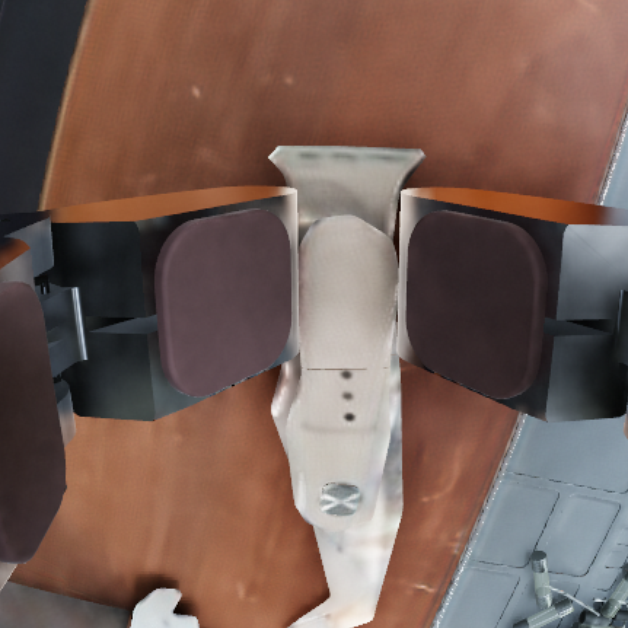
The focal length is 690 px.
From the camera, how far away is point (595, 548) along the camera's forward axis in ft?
0.621

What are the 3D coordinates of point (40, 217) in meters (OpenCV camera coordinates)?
(-0.042, -0.015, 0.099)

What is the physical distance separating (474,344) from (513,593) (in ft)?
0.391

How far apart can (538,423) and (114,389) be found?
0.383ft

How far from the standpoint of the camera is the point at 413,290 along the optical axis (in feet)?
0.412

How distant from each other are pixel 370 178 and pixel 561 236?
5.2 centimetres

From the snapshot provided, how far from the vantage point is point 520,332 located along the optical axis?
4.12 inches

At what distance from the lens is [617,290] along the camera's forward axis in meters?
0.100

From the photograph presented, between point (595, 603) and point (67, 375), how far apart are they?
0.586ft

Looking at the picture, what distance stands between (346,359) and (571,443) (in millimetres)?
75

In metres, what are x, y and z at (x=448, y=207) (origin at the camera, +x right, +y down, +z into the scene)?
(0.023, -0.019, 0.118)

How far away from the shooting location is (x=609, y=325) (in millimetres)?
103

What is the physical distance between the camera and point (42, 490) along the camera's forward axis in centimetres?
7.6

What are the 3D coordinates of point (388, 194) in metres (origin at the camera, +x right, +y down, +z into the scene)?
(0.015, -0.025, 0.142)

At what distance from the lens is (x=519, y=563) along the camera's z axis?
0.627 feet

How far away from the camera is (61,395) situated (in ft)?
0.344

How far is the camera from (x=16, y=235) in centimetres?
8.8
